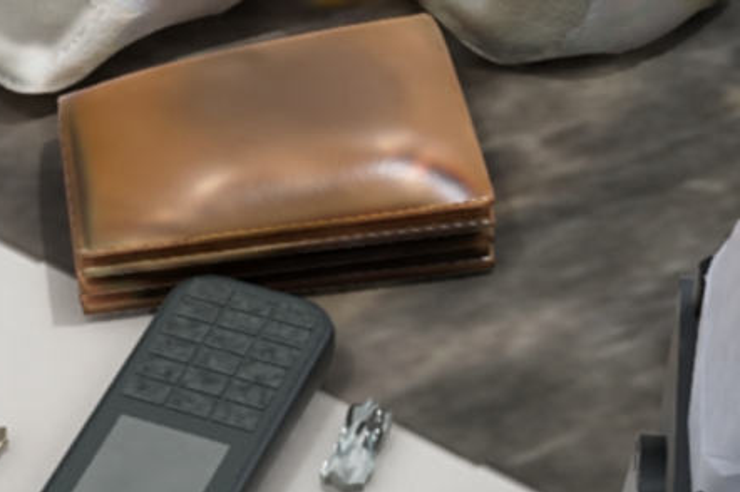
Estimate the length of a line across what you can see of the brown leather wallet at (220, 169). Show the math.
True size ≈ 10.9 cm
Endpoints: (65, 188), (476, 139)
Apparent size = sqrt((476 - 65)^2 + (188 - 139)^2) = 414 px
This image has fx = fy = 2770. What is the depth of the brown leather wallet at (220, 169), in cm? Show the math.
Distance = focal length * true size / apparent size = 2770 * 10.9 / 414 = 72.9 cm
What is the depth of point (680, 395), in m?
0.462
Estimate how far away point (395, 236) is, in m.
0.718
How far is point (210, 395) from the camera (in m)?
0.681
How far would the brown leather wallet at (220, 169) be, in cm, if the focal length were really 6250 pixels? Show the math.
Distance = focal length * true size / apparent size = 6250 * 10.9 / 414 = 164.6 cm
